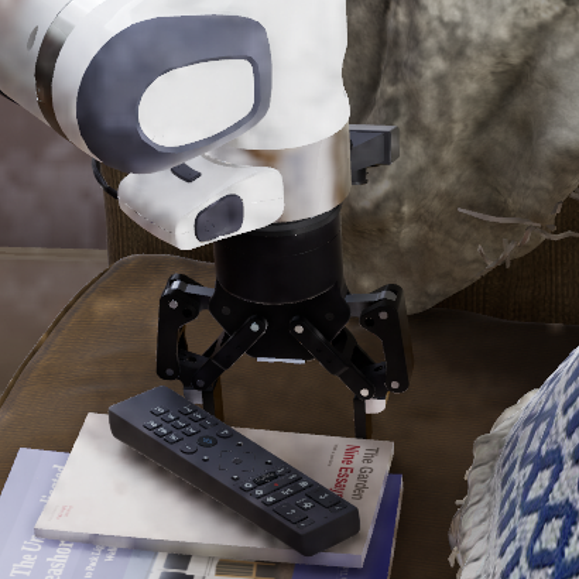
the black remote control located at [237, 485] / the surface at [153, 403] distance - 0.10 m.
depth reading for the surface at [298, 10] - 1.30 m.
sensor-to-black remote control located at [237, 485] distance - 1.38 m.
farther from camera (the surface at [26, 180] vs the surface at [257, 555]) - The surface at [26, 180].
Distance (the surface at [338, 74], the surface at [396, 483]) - 0.25 m.
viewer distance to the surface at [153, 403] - 1.45 m.
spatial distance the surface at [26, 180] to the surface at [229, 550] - 0.99 m.
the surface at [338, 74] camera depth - 1.35 m.
